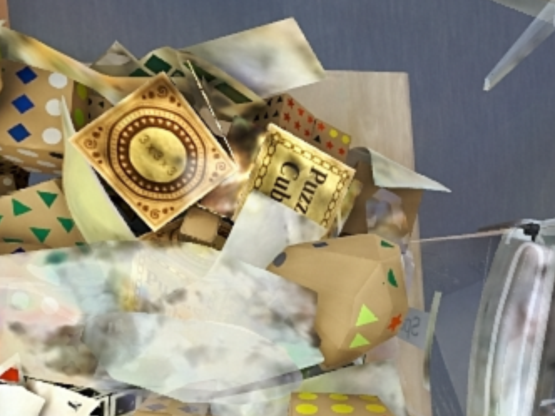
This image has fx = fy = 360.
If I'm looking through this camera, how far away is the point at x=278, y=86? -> Around 24.5 centimetres
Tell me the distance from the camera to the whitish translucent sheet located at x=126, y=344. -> Around 20.0 centimetres
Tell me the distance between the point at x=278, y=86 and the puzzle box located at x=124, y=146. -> Around 9.6 centimetres
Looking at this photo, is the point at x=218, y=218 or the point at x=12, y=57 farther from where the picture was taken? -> The point at x=12, y=57
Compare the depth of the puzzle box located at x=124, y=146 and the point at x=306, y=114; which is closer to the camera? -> The puzzle box located at x=124, y=146
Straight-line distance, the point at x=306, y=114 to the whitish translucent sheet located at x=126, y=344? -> Around 18.4 centimetres
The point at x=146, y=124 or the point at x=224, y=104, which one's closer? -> The point at x=146, y=124
